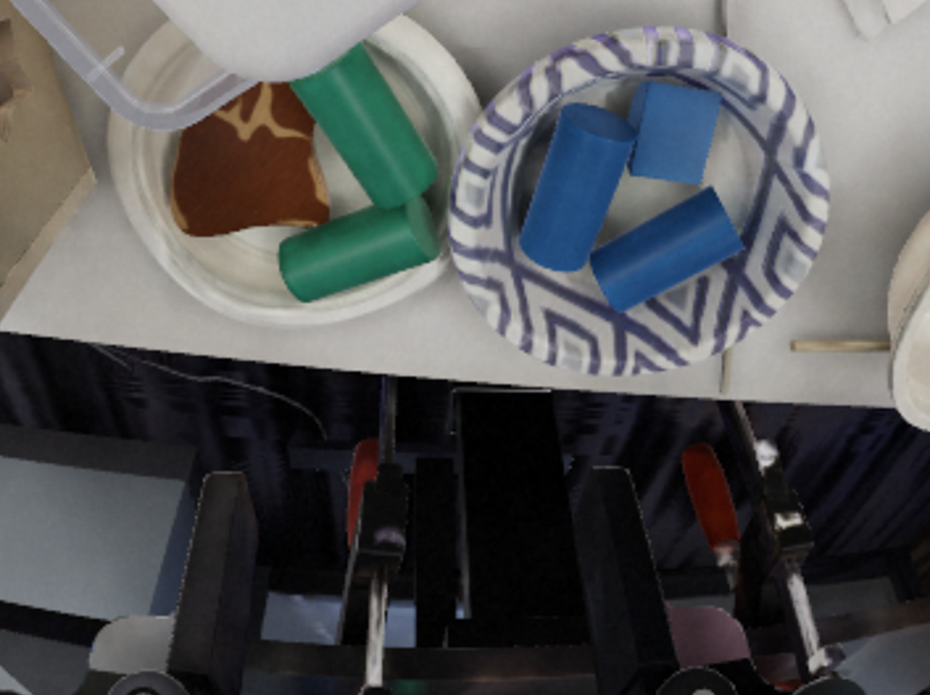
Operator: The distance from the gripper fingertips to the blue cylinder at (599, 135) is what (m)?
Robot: 0.155 metres.
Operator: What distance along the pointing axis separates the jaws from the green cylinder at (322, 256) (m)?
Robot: 0.149 metres.
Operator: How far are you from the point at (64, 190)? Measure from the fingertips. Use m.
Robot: 0.206 metres.
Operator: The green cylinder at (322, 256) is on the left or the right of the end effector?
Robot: Left.
